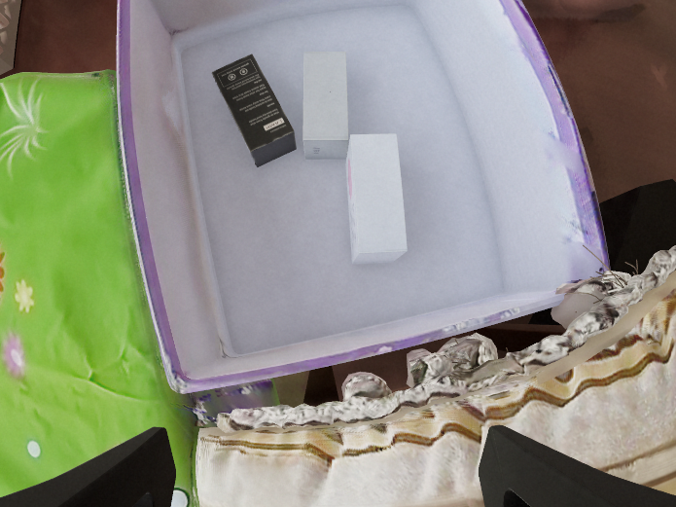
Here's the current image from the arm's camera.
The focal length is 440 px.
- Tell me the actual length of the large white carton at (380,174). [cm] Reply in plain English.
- It comes to about 9.3 cm.
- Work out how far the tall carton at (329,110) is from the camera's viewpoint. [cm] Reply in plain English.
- The tall carton at (329,110) sits about 32.0 cm away.
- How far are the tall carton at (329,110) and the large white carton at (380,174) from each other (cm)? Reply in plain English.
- Roughly 7.1 cm.
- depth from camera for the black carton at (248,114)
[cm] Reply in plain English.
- Around 32.6 cm.
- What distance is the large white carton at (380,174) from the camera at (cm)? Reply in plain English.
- Its depth is about 29.5 cm.
